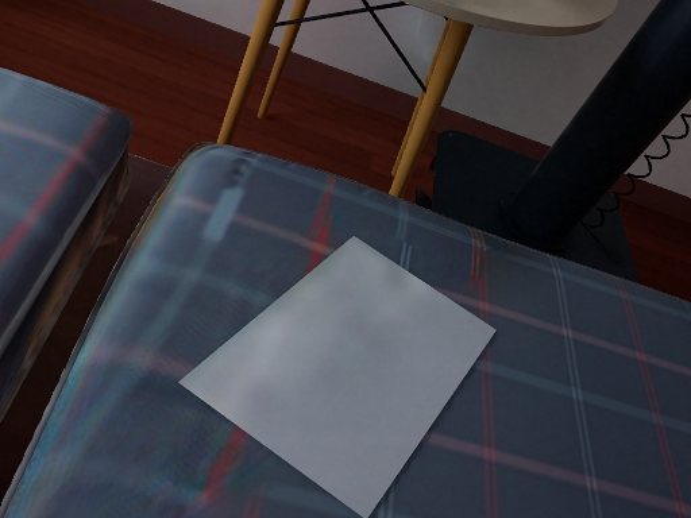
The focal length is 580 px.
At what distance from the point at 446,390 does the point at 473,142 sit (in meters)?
1.038

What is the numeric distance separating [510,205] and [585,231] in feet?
0.718

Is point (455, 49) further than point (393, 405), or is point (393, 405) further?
point (455, 49)

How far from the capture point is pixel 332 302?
648mm

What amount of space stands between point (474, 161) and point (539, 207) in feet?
0.837

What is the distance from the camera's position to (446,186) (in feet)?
4.483

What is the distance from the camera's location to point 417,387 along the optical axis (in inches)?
24.09

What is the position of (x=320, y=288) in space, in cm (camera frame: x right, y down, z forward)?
(-2.8, 3.3, 65.6)

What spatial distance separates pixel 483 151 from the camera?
59.65 inches

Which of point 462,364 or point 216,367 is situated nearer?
point 216,367

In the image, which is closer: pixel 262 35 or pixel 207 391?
pixel 207 391

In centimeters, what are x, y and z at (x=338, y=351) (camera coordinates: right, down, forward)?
(-0.8, 9.7, 60.9)

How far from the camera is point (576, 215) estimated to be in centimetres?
126.6

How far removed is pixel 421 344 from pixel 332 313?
10.7 cm

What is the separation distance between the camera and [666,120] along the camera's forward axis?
108.3cm

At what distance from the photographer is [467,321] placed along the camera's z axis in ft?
2.278

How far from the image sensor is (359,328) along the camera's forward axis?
637mm
